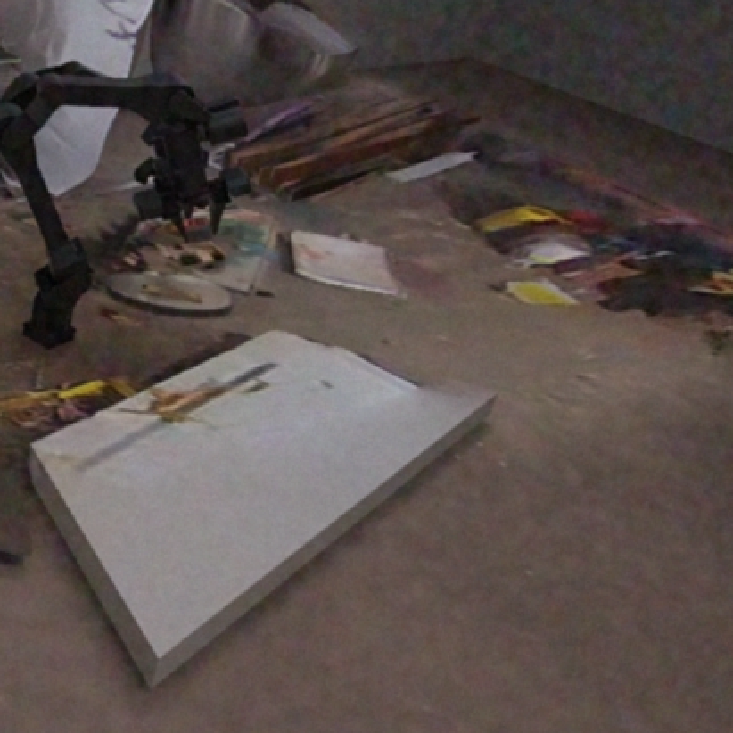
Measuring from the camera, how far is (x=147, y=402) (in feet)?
5.497

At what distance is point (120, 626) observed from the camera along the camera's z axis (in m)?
1.294

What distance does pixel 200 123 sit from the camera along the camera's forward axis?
1.755 meters

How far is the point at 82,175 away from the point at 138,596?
4.443 feet

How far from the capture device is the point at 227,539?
143.9 cm

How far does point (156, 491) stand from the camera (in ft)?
4.873

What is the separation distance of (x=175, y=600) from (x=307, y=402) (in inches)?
22.15

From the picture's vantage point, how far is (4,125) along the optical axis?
1612 millimetres

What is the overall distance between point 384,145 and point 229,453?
5.809 ft

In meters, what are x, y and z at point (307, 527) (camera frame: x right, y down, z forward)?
(-0.080, 0.214, 1.514)

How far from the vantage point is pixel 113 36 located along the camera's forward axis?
2367 millimetres

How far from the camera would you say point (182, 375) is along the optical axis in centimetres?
177.6

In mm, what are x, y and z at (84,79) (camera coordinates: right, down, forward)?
(-418, -425, 1659)

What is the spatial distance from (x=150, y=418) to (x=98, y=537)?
0.994ft

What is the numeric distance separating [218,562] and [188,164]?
2.226 feet

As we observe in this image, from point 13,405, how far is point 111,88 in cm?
49.0

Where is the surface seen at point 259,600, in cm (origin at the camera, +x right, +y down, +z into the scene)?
(-13.6, 29.4, 142.1)

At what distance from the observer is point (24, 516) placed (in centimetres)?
141.7
